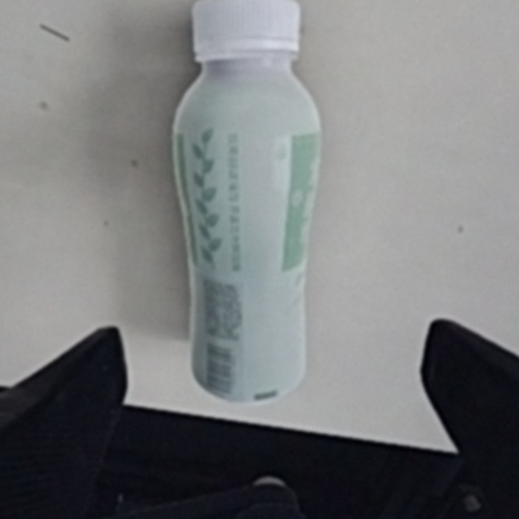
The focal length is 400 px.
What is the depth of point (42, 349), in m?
0.26
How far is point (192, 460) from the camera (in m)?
0.39
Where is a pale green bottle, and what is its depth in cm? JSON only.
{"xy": [230, 145], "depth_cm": 14.1}
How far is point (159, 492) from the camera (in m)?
0.41
